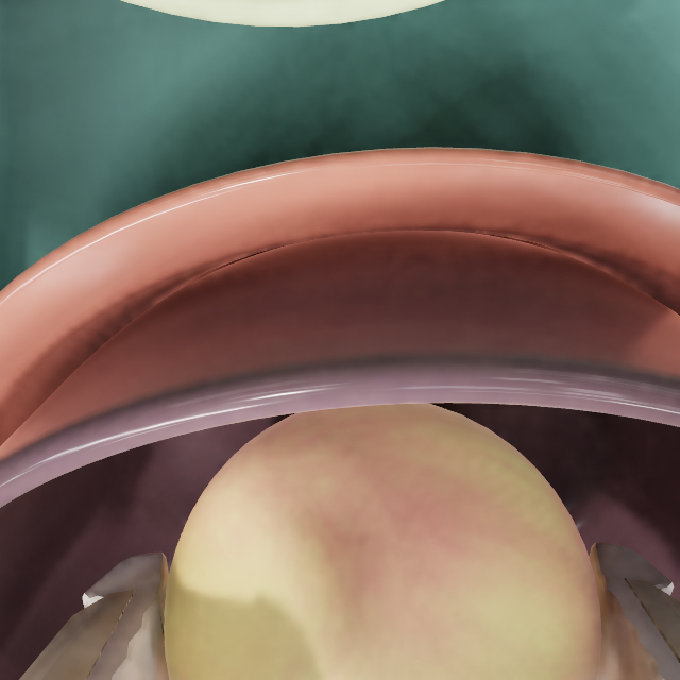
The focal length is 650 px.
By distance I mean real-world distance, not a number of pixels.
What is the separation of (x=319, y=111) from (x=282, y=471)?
0.205ft

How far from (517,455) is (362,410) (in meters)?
0.03

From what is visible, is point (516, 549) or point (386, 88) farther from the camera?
point (386, 88)

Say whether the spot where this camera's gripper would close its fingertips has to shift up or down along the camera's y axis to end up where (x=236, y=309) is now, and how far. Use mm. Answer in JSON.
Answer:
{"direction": "up", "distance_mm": 43}

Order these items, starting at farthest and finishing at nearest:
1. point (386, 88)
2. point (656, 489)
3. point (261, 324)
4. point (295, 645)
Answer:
point (656, 489)
point (386, 88)
point (295, 645)
point (261, 324)

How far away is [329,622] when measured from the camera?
0.09m

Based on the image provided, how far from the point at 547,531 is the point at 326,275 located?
5.4 centimetres

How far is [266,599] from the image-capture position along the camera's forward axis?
98mm

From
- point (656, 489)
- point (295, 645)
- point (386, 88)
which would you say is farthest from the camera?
point (656, 489)

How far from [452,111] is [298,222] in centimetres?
5.5

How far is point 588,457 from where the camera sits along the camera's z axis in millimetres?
141

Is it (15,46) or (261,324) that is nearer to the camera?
(261,324)

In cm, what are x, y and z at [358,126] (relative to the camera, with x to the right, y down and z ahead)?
(0.3, -3.8, 11.7)

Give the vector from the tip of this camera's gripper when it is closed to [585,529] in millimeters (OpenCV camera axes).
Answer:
(49, 4, 29)

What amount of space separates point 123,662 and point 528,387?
0.227 feet

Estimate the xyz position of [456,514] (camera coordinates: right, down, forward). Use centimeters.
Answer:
(1.6, 2.4, 9.1)

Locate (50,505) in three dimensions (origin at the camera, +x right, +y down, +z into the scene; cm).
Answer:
(-5.2, 3.0, 11.7)

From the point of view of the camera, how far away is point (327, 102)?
0.11 metres

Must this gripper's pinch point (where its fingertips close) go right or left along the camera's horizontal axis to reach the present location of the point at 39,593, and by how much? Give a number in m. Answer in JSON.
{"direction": "left", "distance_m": 0.062}

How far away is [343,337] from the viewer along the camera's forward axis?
0.06 m

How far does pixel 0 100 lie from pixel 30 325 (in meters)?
0.05

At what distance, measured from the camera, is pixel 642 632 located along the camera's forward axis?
0.318 feet

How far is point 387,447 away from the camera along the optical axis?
98 mm

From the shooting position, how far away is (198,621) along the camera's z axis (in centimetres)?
9.9

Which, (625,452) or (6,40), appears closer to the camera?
(6,40)

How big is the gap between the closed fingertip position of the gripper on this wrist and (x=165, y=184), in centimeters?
8.0

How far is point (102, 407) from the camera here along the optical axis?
6.2 cm
